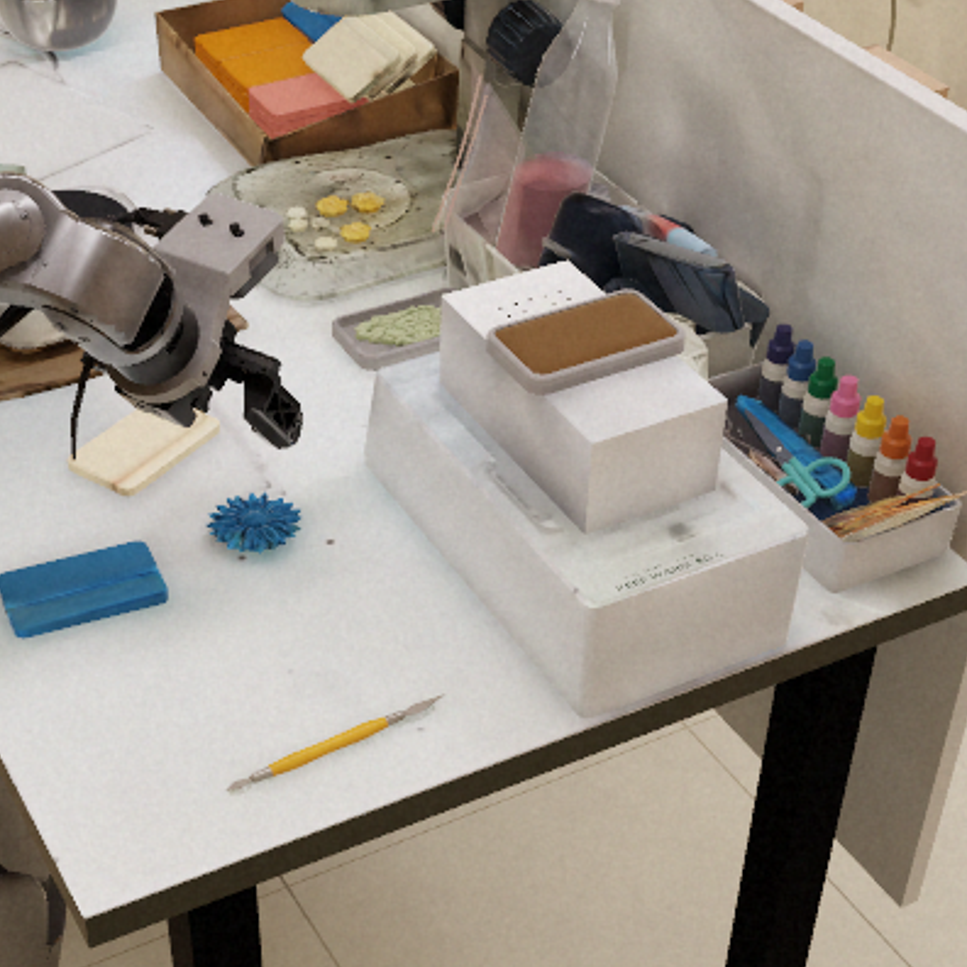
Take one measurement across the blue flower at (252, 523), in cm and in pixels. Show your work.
True size ≈ 5.3 cm
Edge pixels: (212, 530), (300, 516)
Size in the image = √((300 − 212)² + (530 − 516)²) = 89 px
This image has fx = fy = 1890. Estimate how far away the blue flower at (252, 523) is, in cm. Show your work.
Depth = focal length × true size ÷ size in the image = 1890 × 5.3 ÷ 89 = 112.6 cm
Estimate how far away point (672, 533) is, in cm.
100.7
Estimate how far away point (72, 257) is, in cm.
89.6
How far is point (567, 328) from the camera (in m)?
1.027
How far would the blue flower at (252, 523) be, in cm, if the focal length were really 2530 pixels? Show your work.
Depth = focal length × true size ÷ size in the image = 2530 × 5.3 ÷ 89 = 150.7 cm
